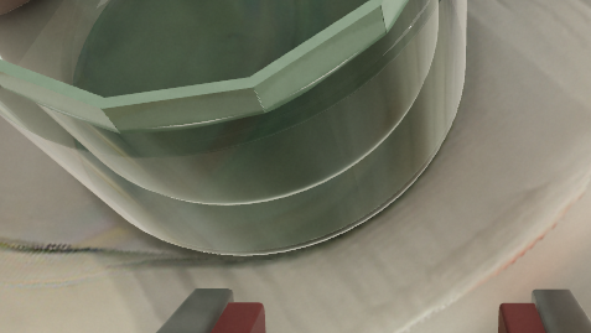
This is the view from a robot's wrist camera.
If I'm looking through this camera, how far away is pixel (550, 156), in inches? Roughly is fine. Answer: Roughly 5 inches.
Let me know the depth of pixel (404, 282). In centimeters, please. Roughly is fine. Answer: Pixel (404, 282) sits about 13 centimeters away.
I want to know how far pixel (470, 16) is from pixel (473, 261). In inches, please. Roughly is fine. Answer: Approximately 2 inches.
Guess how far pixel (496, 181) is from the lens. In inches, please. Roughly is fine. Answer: Pixel (496, 181) sits about 5 inches away.
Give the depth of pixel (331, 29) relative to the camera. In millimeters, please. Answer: I'd say 99 millimeters.
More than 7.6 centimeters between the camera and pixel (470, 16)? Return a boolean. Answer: true
